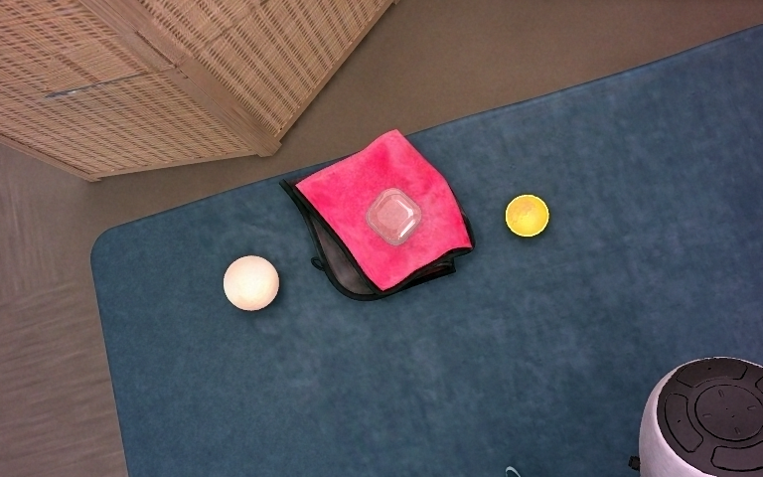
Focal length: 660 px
The direct distance between the clear container at (395, 219) and the yellow fluted cup at (531, 216) works out to 15.5 cm.
The clear container at (395, 219) measures 5.4 cm across.
A grasp on the yellow fluted cup at (531, 216) requires a jaw opening of about 4.6 cm.
For the light pink ball at (244, 273), the width is 6.2 cm.
The clear container at (395, 219) appears at a camera distance of 72.1 cm.
